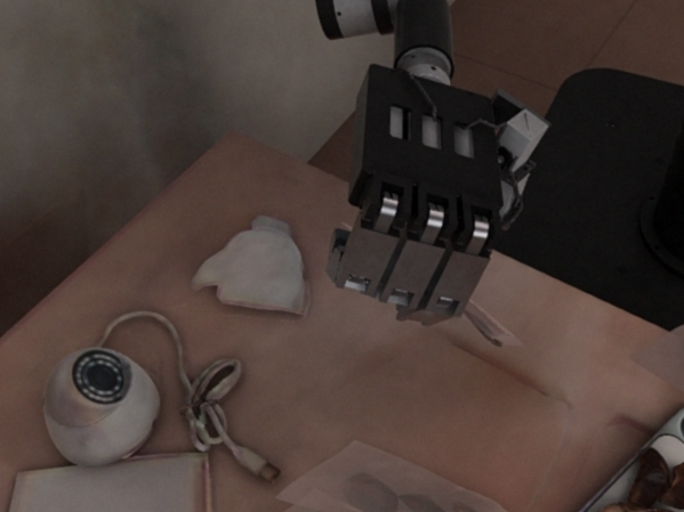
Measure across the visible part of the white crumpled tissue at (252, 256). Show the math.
Real size ≈ 9.3 cm
Endpoints: (246, 306), (258, 215)
Size in pixels = √((258 - 246)² + (306 - 215)²) = 92 px
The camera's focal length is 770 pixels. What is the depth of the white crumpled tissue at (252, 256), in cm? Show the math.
Distance = focal length × real size / size in pixels = 770 × 9.3 / 92 = 77.8 cm
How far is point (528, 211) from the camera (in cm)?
110.3
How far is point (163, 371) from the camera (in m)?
0.71
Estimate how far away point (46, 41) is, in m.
1.01
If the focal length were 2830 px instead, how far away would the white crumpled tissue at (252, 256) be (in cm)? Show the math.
Distance = focal length × real size / size in pixels = 2830 × 9.3 / 92 = 286.1 cm
